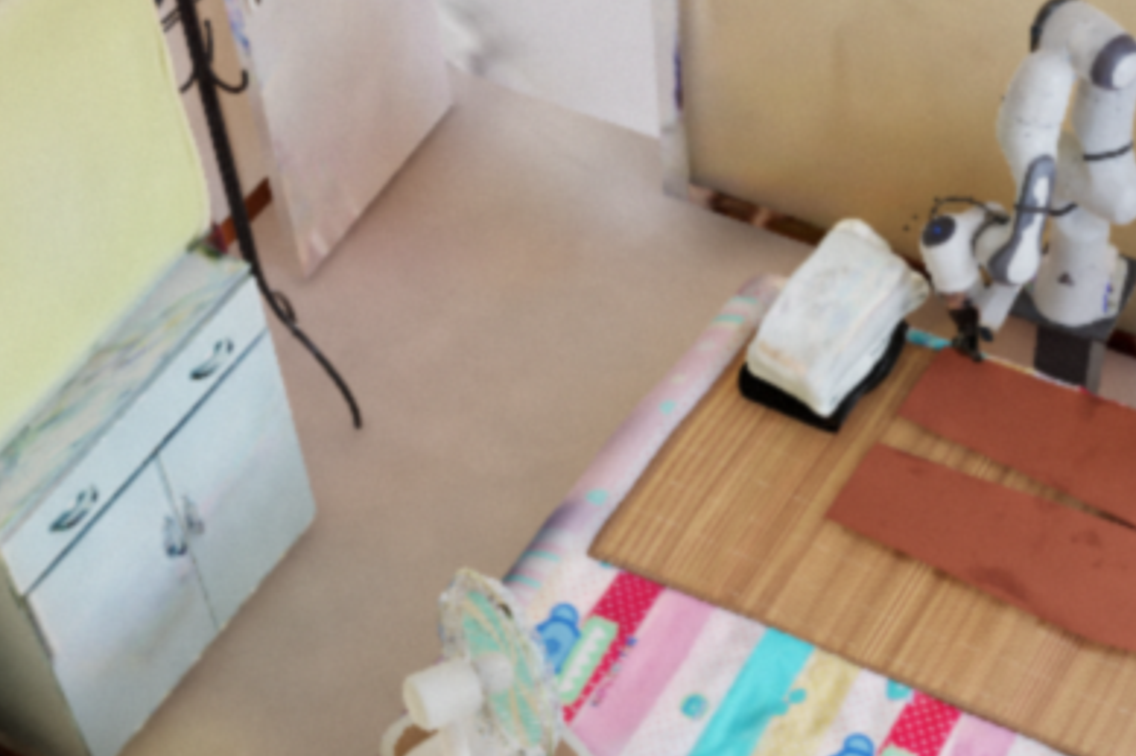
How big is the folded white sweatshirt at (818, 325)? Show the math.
Physical size ≈ 32.8 cm
Opposite edges: (779, 373), (884, 248)
Apparent size = √((884 − 779)² + (373 − 248)²) = 163 px
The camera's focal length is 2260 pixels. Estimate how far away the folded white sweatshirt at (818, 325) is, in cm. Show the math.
Distance = focal length × physical size ÷ apparent size = 2260 × 32.8 ÷ 163 = 454.8 cm
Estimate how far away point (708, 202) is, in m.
5.526
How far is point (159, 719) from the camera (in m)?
4.713
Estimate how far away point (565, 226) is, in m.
5.554
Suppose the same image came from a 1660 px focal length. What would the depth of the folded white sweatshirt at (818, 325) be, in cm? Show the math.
Distance = focal length × physical size ÷ apparent size = 1660 × 32.8 ÷ 163 = 334.0 cm
